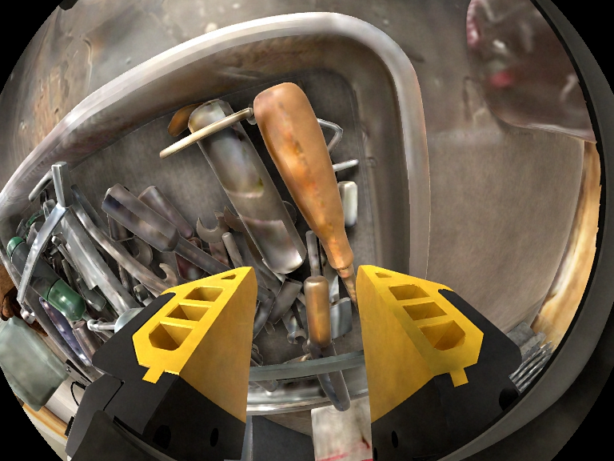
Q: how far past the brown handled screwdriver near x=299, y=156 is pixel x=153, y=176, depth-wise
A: 3.0 centimetres.
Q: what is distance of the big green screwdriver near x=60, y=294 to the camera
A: 11.2 centimetres.
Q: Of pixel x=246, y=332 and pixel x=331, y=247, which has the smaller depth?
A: Pixel x=246, y=332.
